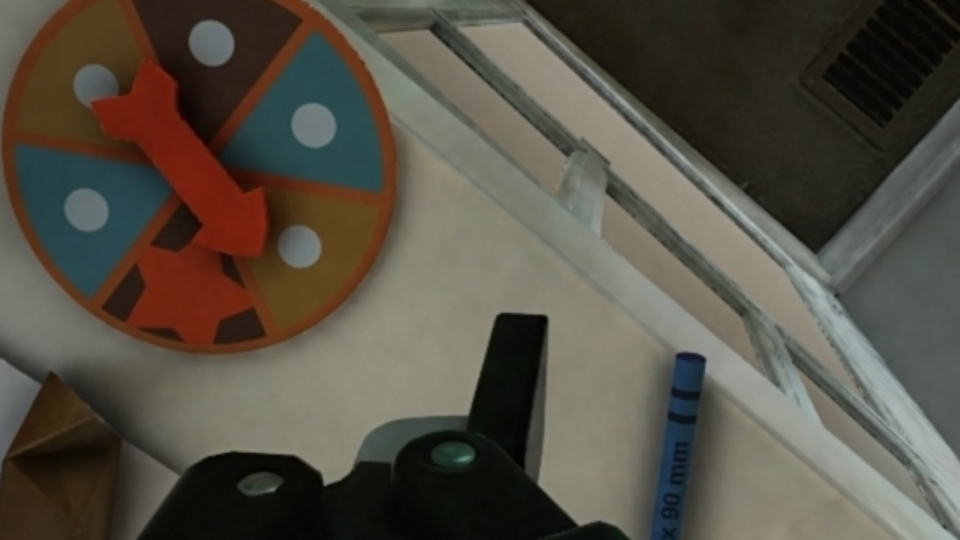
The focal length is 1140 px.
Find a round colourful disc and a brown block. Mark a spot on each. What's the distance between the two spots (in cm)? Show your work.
Round colourful disc: at (201, 109), depth ≈ 27.9 cm
Brown block: at (54, 465), depth ≈ 28.4 cm
Difference across the image ≈ 9.6 cm
Depth difference = 28.4 - 27.9 = 0.5 cm
Distance = √(difference across the image² + depth difference²) = √(9.6² + 0.5²) = 9.6 cm
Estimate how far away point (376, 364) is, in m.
0.30
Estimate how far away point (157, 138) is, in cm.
27.4
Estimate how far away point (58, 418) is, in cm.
27.9
